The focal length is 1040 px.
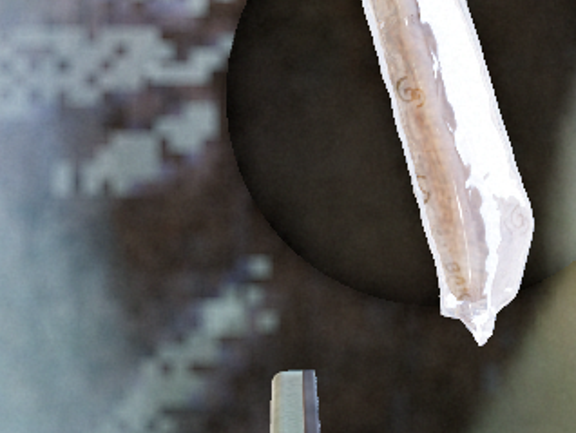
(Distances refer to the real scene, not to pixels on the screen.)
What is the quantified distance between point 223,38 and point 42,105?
134 millimetres

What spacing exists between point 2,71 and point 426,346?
203mm

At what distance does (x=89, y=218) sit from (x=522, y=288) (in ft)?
0.622

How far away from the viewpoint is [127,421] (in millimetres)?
269

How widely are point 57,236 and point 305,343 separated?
4.75 inches

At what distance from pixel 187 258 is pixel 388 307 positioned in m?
0.101

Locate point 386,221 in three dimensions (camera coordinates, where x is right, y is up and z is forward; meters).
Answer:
(0.038, -0.002, 0.402)

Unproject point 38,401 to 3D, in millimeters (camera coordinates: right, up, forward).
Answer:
(-59, -44, 243)

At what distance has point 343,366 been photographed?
35.9 cm

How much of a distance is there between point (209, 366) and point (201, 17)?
0.117m

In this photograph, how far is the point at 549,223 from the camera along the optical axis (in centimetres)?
39.7

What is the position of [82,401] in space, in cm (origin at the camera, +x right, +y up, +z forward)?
(-5.1, -4.6, 25.8)

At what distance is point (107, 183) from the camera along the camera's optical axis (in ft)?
0.976

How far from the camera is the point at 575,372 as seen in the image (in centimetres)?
34.3

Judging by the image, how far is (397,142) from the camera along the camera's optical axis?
395 millimetres

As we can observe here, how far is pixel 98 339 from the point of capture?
27.5 cm

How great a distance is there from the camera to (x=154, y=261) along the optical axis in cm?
31.7

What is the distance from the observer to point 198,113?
0.368m
